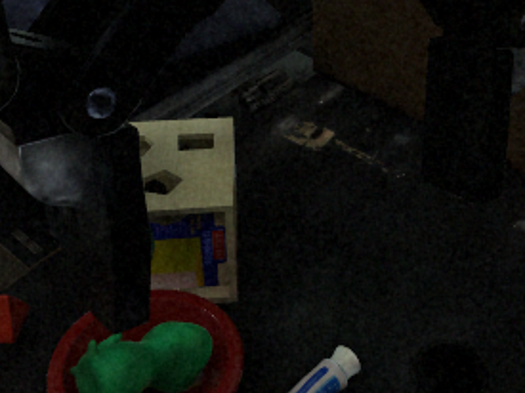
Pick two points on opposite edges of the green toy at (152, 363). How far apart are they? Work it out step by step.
Physical size ≈ 12.3 cm
Opposite edges: (76, 386), (211, 347)
Size in the image = √((211 − 76)² + (386 − 347)²) = 141 px
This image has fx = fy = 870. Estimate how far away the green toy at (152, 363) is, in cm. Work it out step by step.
Depth = focal length × physical size ÷ size in the image = 870 × 12.3 ÷ 141 = 75.9 cm
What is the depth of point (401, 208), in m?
1.053
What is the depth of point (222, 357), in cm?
82.1
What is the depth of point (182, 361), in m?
0.793
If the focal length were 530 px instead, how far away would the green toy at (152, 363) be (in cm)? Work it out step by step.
Depth = focal length × physical size ÷ size in the image = 530 × 12.3 ÷ 141 = 46.2 cm
